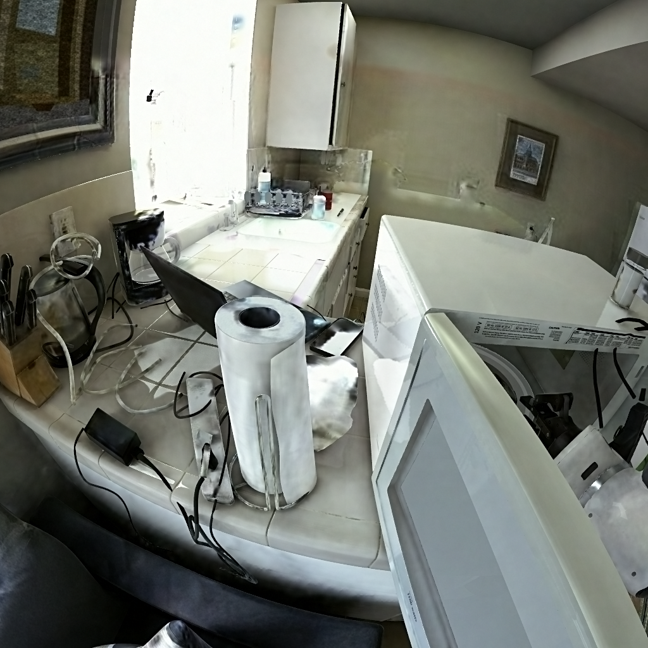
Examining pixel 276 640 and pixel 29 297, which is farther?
pixel 276 640

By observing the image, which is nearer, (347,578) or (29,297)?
(29,297)

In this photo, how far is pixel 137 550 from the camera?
1.709 feet

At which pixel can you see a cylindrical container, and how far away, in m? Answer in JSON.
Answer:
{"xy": [624, 297], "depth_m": 0.347}

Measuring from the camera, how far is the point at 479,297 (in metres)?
0.324

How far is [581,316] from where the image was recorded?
12.38 inches

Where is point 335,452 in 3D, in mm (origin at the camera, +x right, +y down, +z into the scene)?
(19, 211, 502)

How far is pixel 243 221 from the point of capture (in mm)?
1543

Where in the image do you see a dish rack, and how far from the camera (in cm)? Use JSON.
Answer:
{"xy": [261, 210], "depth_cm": 171.6}

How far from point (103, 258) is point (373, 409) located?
844 millimetres

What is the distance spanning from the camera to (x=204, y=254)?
1162mm

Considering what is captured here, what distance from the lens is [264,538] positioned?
384 millimetres

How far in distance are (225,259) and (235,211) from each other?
1.486 feet

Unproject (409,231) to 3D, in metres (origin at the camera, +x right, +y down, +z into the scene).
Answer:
(0.141, -0.152, 0.505)

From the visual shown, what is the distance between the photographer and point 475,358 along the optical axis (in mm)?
234

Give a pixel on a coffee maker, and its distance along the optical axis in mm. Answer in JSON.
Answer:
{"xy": [123, 227], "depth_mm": 703}

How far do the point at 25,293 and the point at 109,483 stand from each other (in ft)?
1.424

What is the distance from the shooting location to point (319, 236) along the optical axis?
1.670m

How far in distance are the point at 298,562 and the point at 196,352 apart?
1.597 ft

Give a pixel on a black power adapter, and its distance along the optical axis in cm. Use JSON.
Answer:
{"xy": [104, 430], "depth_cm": 43.9}

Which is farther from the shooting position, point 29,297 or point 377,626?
point 377,626
